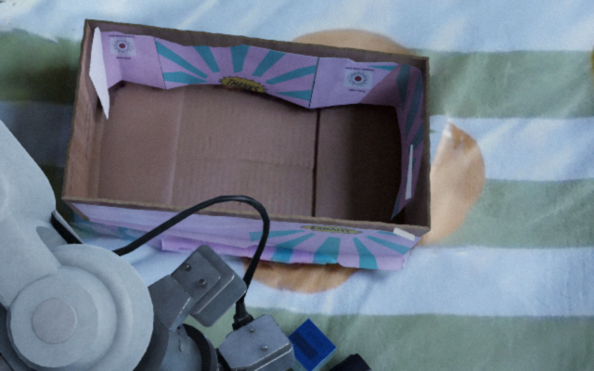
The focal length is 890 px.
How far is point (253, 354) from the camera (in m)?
0.677
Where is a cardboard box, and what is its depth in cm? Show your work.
Location: (300, 134)
Endpoints: (70, 124), (430, 166)
Size in the image = sqrt((430 - 70)**2 + (166 - 124)**2) = 362 px
Actual size ~ 33.3 cm
Distance from the camera = focal length * actual size / size in the image = 890 * 33.3 / 362 = 81.9 cm
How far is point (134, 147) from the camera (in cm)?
87.7
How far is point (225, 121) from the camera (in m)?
0.896
